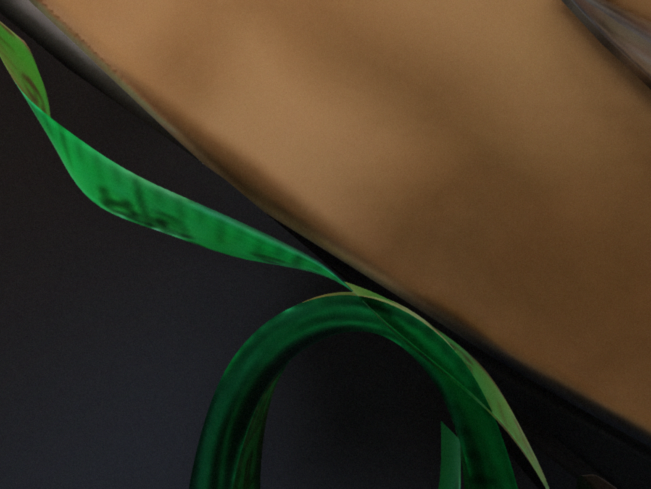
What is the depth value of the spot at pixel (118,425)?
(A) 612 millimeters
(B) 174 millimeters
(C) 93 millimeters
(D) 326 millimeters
(B) 174 millimeters
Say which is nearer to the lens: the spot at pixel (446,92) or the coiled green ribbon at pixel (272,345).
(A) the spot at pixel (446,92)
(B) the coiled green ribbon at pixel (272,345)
(B) the coiled green ribbon at pixel (272,345)
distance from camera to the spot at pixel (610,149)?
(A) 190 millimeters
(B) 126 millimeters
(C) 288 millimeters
(A) 190 millimeters
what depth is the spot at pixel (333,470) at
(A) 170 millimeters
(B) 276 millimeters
(A) 170 millimeters
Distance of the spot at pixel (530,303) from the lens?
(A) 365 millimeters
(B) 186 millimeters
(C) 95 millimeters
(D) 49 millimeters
(B) 186 millimeters
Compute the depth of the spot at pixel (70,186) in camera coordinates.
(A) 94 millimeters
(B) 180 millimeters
(B) 180 millimeters
